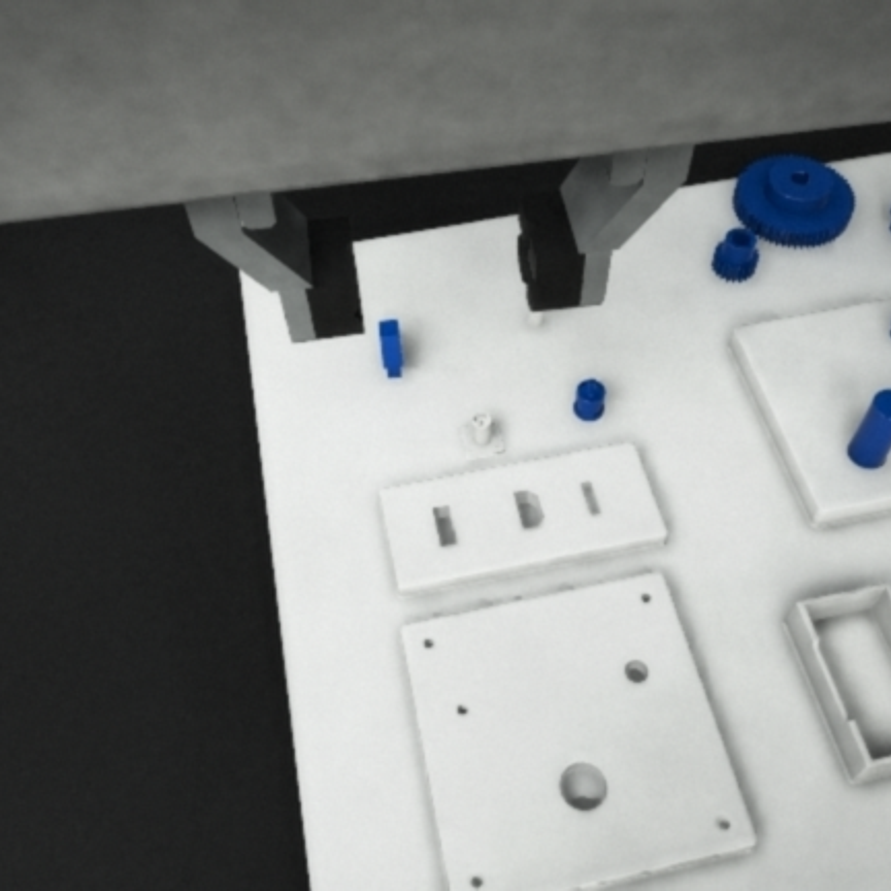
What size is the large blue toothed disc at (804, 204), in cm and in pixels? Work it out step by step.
Physical size ≈ 6.2 cm
Edges: (736, 182), (849, 219)
Size in the image = √((849 - 736)² + (219 - 182)²) = 119 px
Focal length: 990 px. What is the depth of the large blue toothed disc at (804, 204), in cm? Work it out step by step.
Distance = focal length · physical size / size in the image = 990 · 6.2 / 119 = 51.6 cm
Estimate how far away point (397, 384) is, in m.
0.475
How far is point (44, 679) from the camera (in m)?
0.403
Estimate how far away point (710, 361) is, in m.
0.479
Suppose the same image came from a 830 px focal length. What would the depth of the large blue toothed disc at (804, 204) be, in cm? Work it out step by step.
Distance = focal length · physical size / size in the image = 830 · 6.2 / 119 = 43.2 cm
